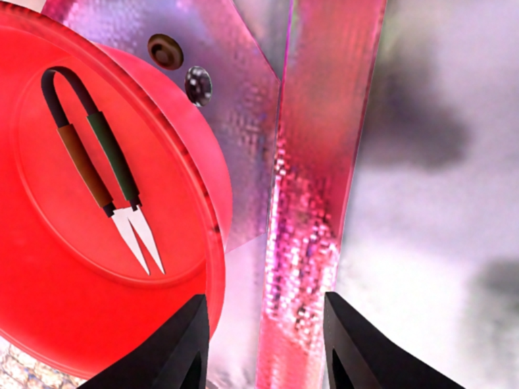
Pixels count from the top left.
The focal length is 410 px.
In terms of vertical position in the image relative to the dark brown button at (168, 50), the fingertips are further down.
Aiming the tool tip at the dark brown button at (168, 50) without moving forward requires 36 millimetres to the left and 61 millimetres up.
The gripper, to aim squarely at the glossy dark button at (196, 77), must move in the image up.
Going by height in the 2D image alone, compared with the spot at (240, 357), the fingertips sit higher.
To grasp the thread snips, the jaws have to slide left.
